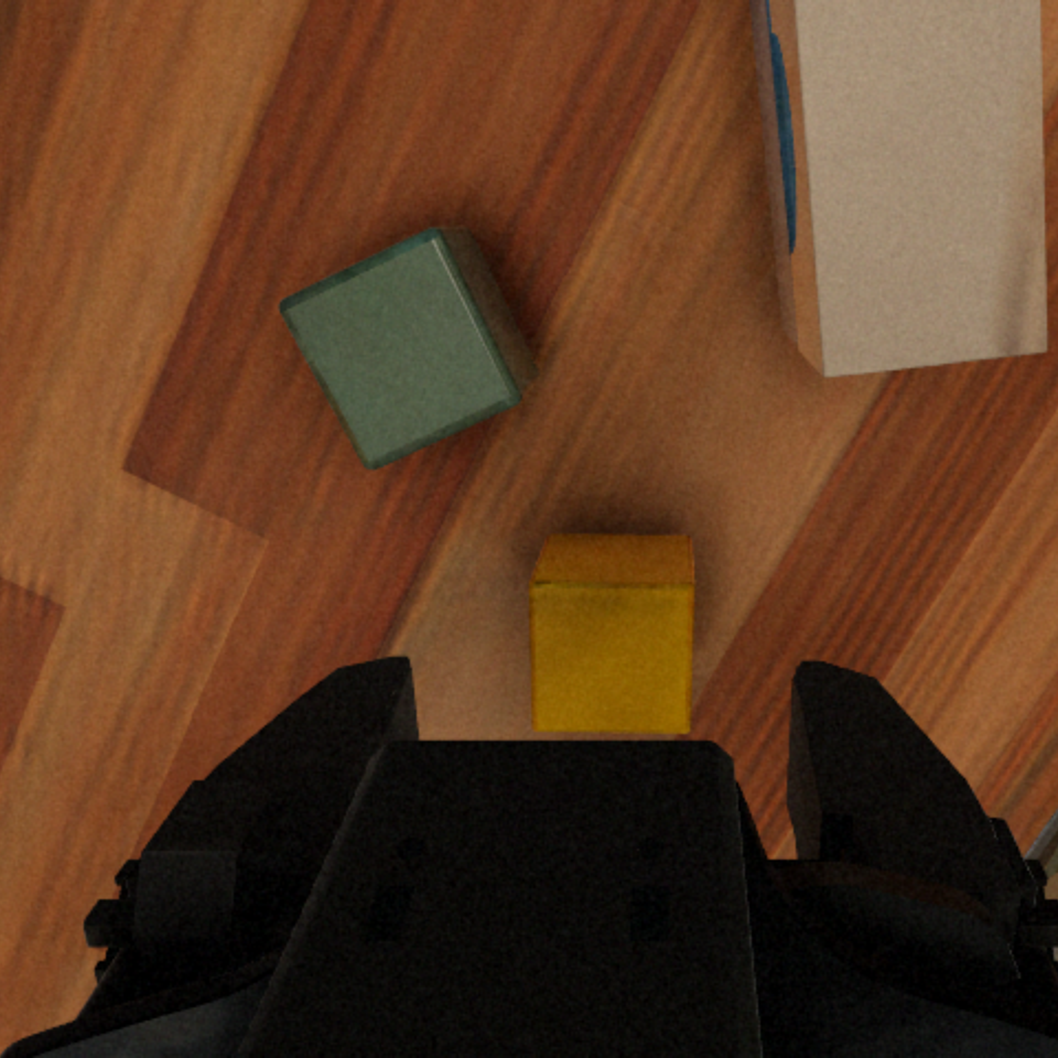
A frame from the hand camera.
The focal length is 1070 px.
(1) Would a 7 centimetres slot accommodate the green cube at (419, 318) widthwise?
Solution: yes
(2) How wide should I open the fingers to get around the yellow cube at (600, 613)? Spell it out.
Solution: three centimetres
